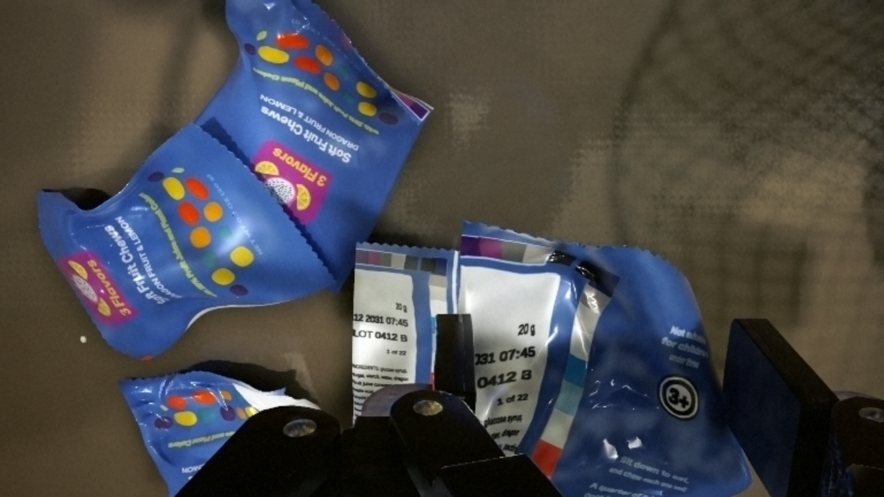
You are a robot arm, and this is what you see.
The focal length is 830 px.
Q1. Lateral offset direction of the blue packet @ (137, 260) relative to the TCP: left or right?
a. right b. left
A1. b

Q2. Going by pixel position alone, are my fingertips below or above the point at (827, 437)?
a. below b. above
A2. b

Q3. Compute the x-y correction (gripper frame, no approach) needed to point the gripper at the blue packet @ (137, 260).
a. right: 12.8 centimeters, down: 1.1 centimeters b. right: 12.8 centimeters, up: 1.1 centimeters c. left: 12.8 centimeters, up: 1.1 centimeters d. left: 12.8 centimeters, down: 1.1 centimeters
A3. d

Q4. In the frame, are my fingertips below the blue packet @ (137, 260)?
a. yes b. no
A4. a

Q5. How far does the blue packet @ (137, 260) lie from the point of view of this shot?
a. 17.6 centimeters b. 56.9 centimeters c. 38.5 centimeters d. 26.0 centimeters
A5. d

